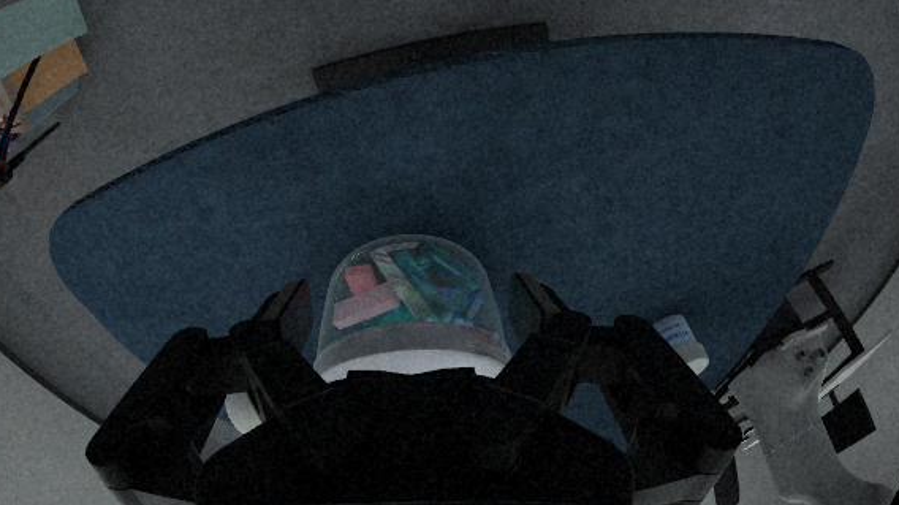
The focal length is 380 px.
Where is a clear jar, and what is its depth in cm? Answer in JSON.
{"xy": [450, 290], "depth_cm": 16.7}
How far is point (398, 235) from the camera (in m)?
0.198
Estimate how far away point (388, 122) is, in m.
0.155
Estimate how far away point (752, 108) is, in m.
0.142
